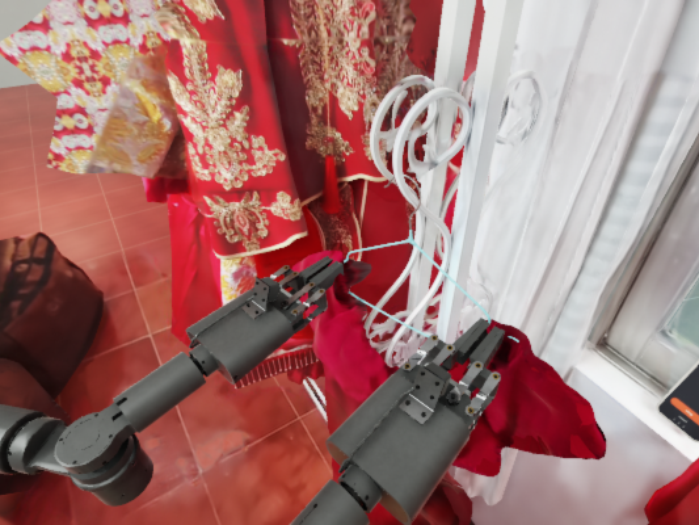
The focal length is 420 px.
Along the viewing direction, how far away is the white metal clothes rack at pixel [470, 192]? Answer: 0.524 m
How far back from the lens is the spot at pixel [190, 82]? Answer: 0.582 m
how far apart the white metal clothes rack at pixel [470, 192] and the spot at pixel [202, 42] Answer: 0.396 m
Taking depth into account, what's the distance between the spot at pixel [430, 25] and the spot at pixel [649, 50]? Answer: 0.294 m
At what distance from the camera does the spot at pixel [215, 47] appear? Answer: 0.562 m
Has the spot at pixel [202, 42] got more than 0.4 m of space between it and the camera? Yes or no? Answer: yes
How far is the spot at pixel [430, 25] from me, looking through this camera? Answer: 0.625 m
